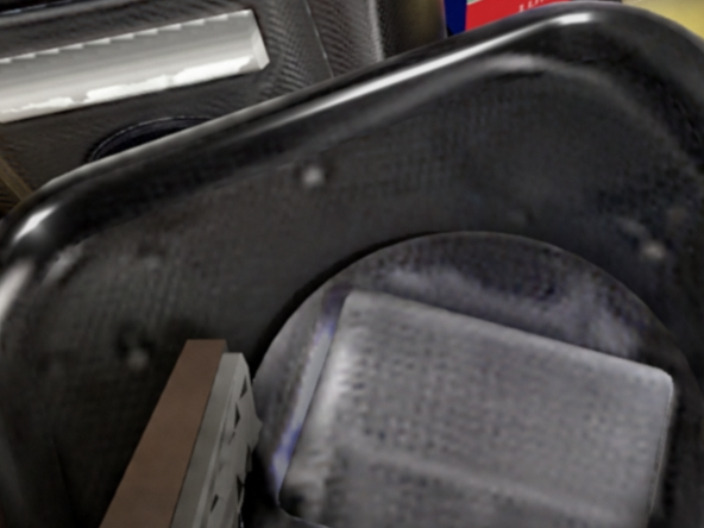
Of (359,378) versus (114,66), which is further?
(114,66)

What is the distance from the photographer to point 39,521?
0.105m

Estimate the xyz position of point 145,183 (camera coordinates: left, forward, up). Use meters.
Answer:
(0.031, 0.122, 0.012)

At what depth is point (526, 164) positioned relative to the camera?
0.121 meters

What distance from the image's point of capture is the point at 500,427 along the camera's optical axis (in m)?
0.090

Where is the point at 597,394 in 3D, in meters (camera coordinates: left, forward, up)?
(-0.029, 0.090, -0.016)

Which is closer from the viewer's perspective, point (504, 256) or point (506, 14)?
point (504, 256)

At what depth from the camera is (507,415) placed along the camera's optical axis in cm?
9.0

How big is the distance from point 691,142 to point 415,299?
53 mm

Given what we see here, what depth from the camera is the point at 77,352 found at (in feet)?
0.383

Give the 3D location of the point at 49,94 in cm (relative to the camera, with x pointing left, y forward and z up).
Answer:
(6.4, 17.7, 3.6)

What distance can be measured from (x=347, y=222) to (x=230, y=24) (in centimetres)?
7.1

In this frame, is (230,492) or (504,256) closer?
(230,492)

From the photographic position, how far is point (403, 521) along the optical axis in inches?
3.43

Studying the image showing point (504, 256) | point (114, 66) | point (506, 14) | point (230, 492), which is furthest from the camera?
point (506, 14)

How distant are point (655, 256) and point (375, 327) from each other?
0.047 meters

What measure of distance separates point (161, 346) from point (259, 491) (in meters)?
0.028

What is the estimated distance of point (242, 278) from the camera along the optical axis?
118 millimetres

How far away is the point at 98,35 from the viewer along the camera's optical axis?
0.557 feet

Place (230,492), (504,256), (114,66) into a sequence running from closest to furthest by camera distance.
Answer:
(230,492) → (504,256) → (114,66)

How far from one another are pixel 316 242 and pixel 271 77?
3.29 inches

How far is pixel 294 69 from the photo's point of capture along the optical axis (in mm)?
190
